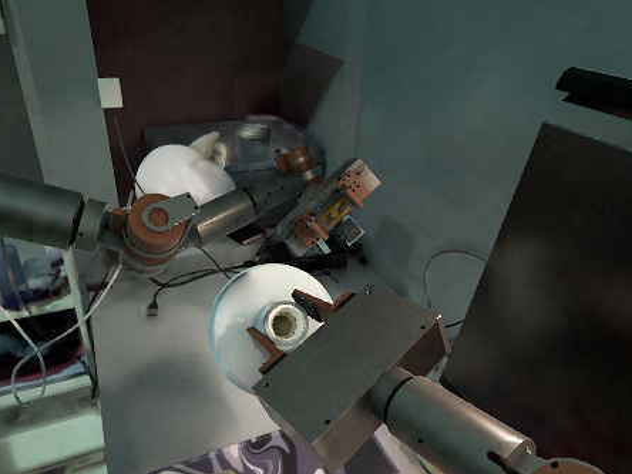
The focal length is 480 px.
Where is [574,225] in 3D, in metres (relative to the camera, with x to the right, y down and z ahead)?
(0.228, -0.010, 0.430)

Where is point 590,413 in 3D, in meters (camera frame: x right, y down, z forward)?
(0.242, 0.156, 0.426)

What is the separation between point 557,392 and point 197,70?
0.93m

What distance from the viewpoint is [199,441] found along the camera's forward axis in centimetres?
60.1

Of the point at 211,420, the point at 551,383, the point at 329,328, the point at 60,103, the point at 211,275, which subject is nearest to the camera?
the point at 329,328

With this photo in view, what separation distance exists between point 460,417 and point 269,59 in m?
0.99

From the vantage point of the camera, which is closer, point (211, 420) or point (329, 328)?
point (329, 328)

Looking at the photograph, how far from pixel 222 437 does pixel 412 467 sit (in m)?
0.24

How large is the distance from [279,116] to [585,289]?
0.90 meters

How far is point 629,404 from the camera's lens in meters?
0.40

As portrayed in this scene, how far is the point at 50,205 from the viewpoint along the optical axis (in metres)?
0.55

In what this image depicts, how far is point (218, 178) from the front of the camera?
2.930ft

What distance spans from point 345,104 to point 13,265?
2.224ft

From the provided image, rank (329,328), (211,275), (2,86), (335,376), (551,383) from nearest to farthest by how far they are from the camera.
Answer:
(335,376) < (329,328) < (551,383) < (211,275) < (2,86)

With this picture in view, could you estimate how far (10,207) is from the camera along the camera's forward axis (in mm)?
532

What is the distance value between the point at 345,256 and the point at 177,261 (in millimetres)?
326

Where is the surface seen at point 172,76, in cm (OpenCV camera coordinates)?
(-31.0, -34.7, 104.4)

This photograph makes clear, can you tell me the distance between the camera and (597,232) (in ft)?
1.36

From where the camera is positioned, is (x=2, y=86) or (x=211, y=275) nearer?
(x=211, y=275)

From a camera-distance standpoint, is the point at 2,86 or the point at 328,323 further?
the point at 2,86

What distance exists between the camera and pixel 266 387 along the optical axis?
384mm

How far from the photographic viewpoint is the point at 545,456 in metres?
0.47

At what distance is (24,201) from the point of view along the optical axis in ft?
1.76
